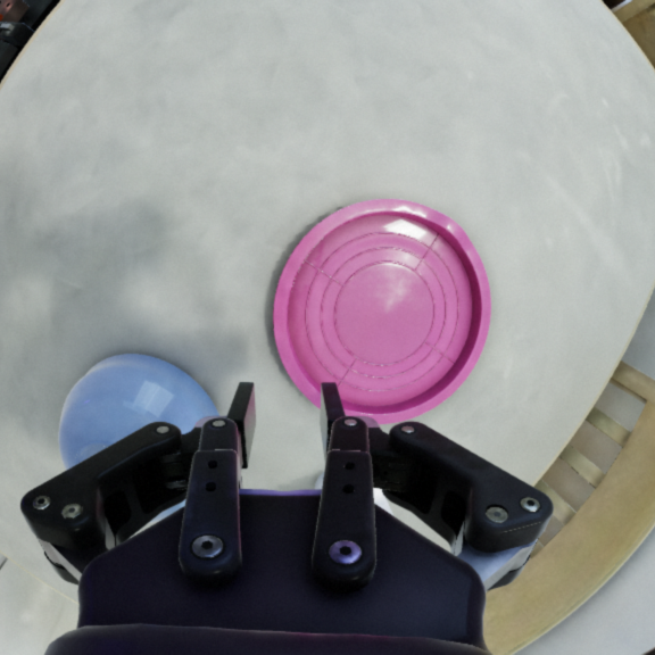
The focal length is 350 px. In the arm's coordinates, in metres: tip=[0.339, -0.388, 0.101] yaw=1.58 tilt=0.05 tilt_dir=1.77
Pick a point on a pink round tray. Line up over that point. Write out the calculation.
Pink round tray: pixel (376, 290)
Going straight down, the gripper lands at: (285, 343)
Offset right in the picture ≈ 0.071 m
Offset up in the picture ≈ 0.037 m
Picture right, in the arm's axes = (cos(yaw), sin(yaw)) = (cos(1.58), sin(1.58)) = (-0.009, 1.000)
Picture up, in the arm's axes = (-sin(yaw), cos(yaw)) = (-1.000, -0.009)
Move = offset right × picture right + offset up × picture up = 0.071 × (-0.009, 1.000) + 0.037 × (-1.000, -0.009) = (-0.038, 0.071) m
New position = tip + move = (0.339, -0.388) + (-0.038, 0.071) = (0.301, -0.317) m
Length of the move = √((-0.038)² + 0.071²) = 0.081 m
Already lined up (within 0.02 m)? 0.081 ≥ 0.02, so no
